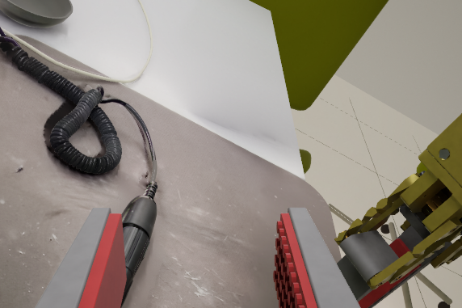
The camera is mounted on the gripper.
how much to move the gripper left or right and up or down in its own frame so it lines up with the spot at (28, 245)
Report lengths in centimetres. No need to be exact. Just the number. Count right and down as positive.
-12, 11
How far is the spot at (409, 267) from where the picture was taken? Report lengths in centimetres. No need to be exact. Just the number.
28
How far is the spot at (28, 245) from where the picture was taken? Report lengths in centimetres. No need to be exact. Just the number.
36
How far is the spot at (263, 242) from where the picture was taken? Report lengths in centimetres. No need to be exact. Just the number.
51
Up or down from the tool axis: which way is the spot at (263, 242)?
down
